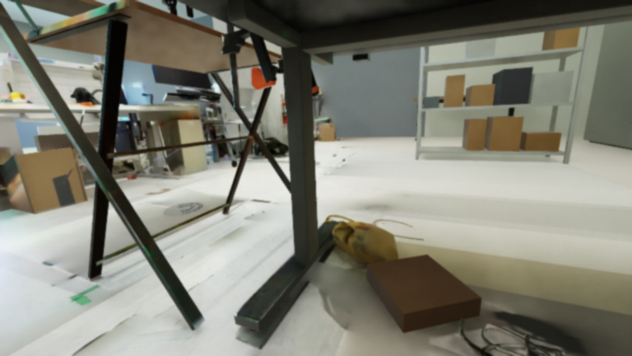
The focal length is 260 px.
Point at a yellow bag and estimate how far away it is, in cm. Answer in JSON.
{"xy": [367, 249], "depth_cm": 84.3}
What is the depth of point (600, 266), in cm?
79.3
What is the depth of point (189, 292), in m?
0.747
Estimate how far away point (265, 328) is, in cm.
60.9
